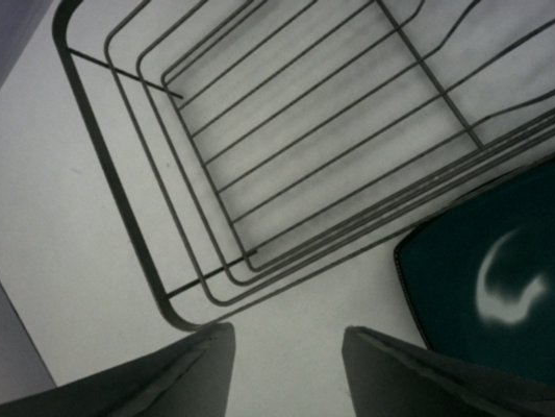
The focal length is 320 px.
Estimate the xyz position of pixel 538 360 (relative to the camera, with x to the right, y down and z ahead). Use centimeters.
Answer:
(17.2, 10.0, 21.1)

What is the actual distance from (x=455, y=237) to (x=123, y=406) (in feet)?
0.78

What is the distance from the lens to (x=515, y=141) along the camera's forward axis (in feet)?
0.60

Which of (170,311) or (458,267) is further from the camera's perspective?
(458,267)

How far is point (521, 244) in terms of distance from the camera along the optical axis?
0.22m

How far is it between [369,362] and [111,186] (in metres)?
0.19

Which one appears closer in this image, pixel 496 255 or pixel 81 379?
pixel 81 379

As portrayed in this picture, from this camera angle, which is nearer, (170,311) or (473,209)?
(170,311)

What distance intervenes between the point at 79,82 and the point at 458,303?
1.022 feet

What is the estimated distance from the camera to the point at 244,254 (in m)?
0.27

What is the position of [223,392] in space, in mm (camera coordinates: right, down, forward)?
(-14, 46, 80)

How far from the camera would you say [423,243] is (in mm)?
228

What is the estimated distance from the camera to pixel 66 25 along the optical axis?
238 mm

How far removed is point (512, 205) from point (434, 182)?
66mm

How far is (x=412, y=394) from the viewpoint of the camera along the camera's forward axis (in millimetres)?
52

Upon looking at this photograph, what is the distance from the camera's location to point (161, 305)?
19.0 cm

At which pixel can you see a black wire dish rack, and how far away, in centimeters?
(121, 200), 20.7 centimeters

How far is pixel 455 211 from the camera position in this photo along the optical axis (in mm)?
223
